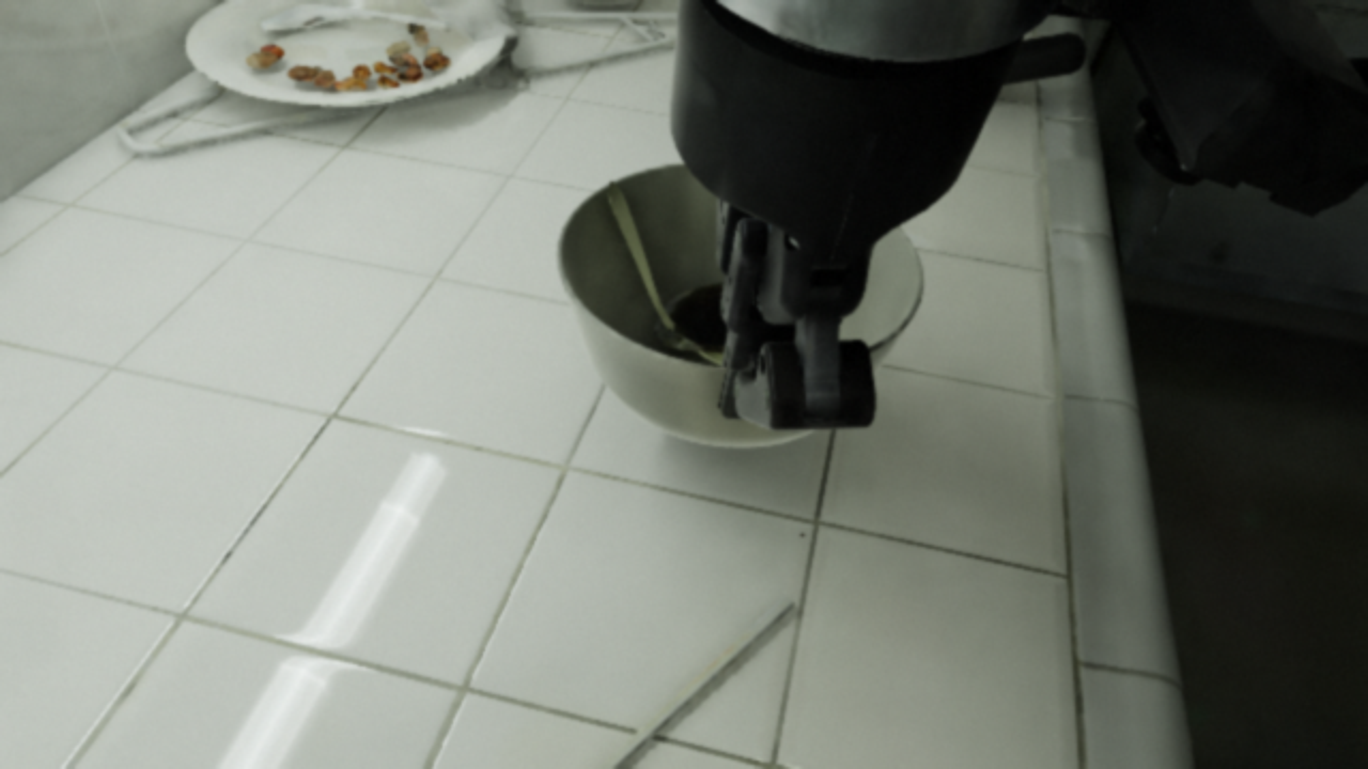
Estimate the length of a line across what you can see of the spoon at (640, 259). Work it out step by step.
Physical span ≈ 7.1 cm
Opposite edges: (609, 181), (669, 330)
Apparent span = √((669 − 609)² + (330 − 181)²) = 161 px
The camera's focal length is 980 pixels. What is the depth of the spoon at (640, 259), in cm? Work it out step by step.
Depth = focal length × physical span ÷ apparent span = 980 × 7.1 ÷ 161 = 43.2 cm
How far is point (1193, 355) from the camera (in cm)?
200.8
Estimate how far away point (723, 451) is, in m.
0.44
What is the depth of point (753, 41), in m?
0.20
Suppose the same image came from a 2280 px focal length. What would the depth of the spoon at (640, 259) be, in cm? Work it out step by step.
Depth = focal length × physical span ÷ apparent span = 2280 × 7.1 ÷ 161 = 100.5 cm
